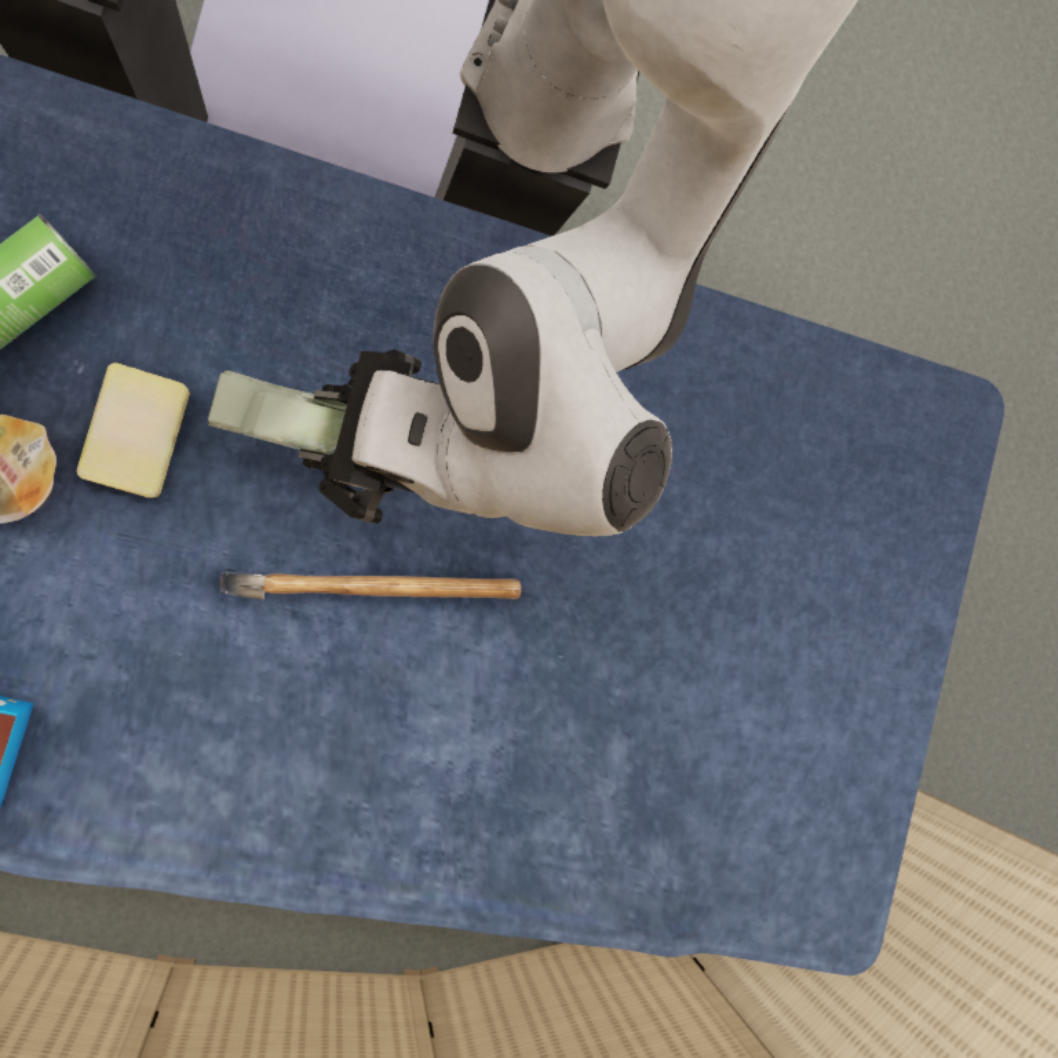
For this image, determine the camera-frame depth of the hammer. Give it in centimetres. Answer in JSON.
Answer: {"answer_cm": 85.3}
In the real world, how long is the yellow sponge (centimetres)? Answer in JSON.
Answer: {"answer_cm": 11.2}
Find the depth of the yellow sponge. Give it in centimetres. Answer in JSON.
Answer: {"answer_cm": 87.8}
